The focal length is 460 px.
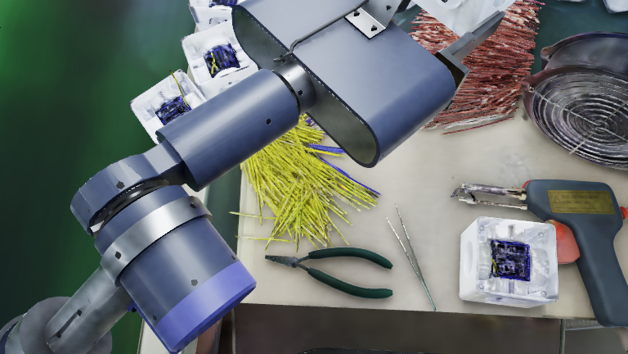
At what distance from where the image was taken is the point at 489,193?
0.53 meters

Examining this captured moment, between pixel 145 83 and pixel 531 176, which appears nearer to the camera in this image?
pixel 531 176

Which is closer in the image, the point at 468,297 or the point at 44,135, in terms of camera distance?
the point at 468,297

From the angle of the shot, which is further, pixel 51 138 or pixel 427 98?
pixel 51 138

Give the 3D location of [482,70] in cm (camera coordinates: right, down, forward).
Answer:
(21.5, -13.6, 58.0)

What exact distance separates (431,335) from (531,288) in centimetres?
74.8

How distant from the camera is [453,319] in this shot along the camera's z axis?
1189mm

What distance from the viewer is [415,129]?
32.0cm

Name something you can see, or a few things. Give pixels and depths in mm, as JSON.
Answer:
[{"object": "piled yellow wires", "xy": [315, 170], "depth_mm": 572}, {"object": "pliers", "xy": [294, 260], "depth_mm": 528}, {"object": "white connector housing", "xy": [496, 258], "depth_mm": 464}, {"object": "piled brown wires", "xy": [507, 68], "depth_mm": 576}]

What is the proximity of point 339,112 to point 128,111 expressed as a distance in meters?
0.45

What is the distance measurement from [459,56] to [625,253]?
0.34 metres

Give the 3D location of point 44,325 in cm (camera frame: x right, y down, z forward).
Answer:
(-17.6, 9.7, 29.7)

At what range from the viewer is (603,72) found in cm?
43.6

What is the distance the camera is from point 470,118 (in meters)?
0.58

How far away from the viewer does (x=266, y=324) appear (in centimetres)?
121.6

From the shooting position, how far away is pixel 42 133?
646 millimetres

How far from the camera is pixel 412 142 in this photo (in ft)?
1.90

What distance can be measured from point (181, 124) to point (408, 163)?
353mm
